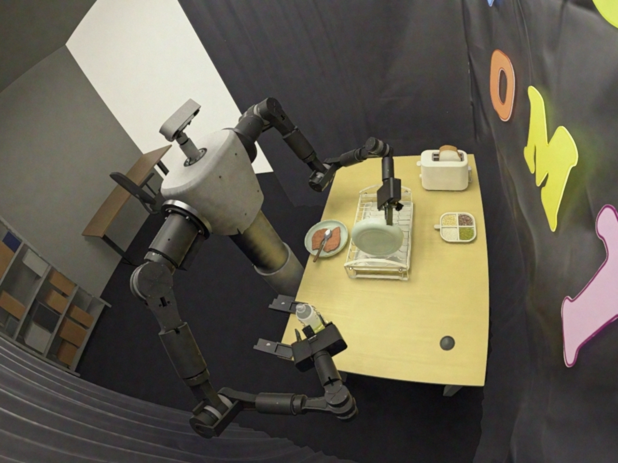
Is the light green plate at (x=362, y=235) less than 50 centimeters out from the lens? no
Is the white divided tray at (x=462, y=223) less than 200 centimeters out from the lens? yes
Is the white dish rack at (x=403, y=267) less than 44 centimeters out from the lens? no
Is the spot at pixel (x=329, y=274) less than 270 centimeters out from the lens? yes
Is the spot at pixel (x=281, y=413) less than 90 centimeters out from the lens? yes
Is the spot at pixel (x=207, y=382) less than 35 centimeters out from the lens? no
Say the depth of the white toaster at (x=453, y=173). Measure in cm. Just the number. 112.9
